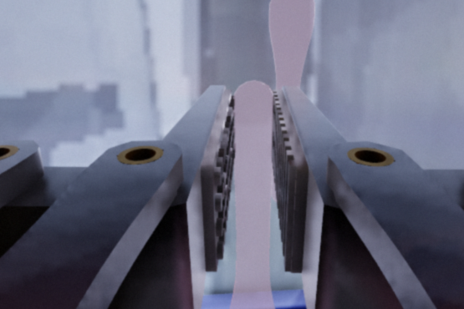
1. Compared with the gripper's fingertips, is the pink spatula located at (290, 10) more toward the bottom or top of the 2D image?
top
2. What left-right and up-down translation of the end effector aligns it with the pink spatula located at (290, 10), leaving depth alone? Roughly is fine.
2 cm to the right, then 3 cm up
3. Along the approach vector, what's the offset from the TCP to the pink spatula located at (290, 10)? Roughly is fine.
~7 cm
